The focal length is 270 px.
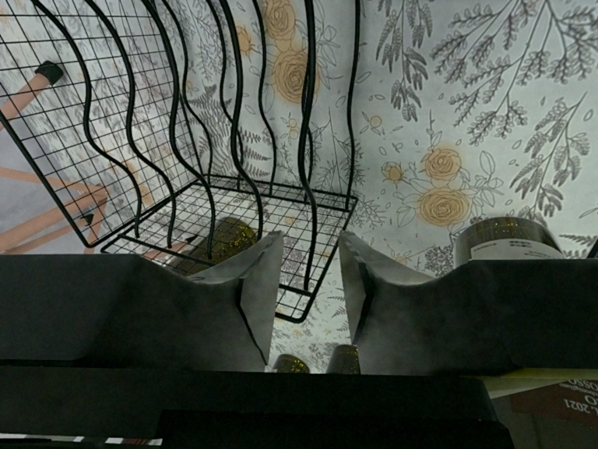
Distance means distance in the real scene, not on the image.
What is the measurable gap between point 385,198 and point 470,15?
141 millimetres

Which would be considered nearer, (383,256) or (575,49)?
(383,256)

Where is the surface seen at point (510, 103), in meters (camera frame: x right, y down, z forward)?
(0.143, -0.082, 0.180)

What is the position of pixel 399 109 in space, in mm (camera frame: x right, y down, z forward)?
(79, -90, 208)

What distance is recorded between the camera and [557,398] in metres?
0.113

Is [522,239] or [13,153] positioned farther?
[13,153]

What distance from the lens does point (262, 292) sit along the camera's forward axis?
3.98 inches

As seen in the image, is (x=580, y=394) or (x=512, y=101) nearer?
(x=580, y=394)

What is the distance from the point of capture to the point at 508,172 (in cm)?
20.3

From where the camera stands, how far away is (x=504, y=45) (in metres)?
0.166

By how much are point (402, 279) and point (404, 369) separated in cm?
2.1

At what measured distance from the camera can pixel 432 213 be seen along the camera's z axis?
246 mm

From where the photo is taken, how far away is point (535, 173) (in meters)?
0.197

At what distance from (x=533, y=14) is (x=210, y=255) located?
0.257m

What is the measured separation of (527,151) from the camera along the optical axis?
19.1cm

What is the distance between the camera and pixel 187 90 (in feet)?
0.903

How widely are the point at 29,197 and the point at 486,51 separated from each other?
0.649 meters

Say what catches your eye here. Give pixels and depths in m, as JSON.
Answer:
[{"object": "black wire wine rack", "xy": [310, 67], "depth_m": 0.116}]
